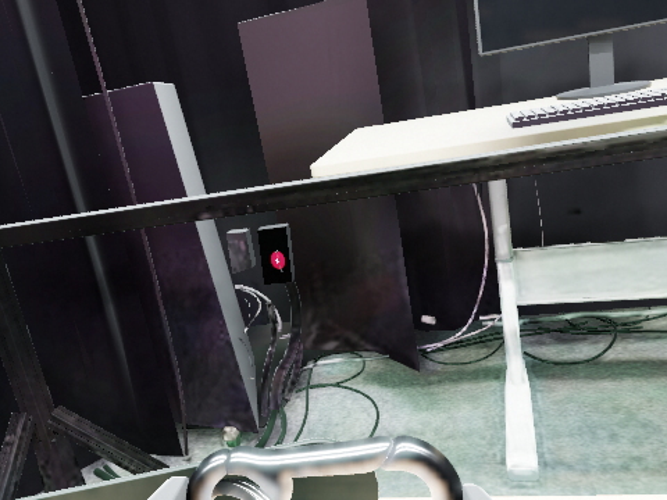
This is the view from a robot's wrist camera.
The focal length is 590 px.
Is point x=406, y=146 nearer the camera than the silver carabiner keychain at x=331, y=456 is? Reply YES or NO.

NO

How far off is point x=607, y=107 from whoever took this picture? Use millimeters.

1053 millimeters

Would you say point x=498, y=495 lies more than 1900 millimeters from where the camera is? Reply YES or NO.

NO

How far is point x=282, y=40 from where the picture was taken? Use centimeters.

174.8 centimeters

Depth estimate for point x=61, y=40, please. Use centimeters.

128.4 centimeters

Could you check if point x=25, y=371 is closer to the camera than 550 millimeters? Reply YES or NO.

NO

